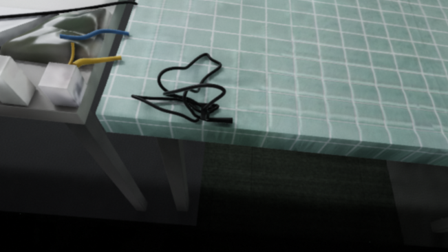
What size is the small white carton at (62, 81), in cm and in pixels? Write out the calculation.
Actual size ≈ 5.6 cm
Edges: (60, 105), (65, 64)
Apparent size = sqrt((65 - 60)^2 + (105 - 64)^2) = 41 px
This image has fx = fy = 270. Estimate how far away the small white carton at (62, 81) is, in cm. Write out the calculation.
Distance = focal length * actual size / apparent size = 270 * 5.6 / 41 = 36.9 cm
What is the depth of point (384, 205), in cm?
118.4
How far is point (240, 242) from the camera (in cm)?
105.4
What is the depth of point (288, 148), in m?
0.438
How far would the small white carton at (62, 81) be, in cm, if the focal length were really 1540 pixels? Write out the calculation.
Distance = focal length * actual size / apparent size = 1540 * 5.6 / 41 = 210.3 cm
